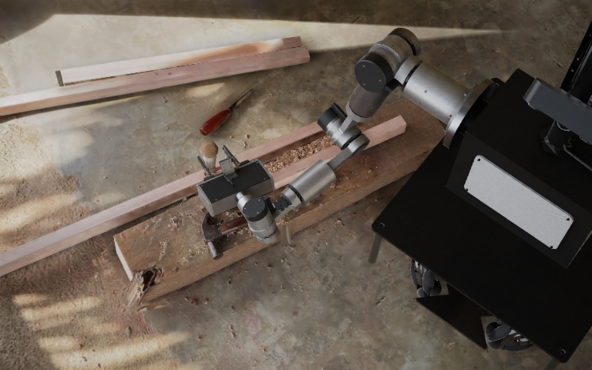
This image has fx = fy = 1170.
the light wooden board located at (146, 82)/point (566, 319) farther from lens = the light wooden board located at (146, 82)
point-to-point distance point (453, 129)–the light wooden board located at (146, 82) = 1.07 meters
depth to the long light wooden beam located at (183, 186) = 2.86 meters
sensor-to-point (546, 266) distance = 2.51 meters
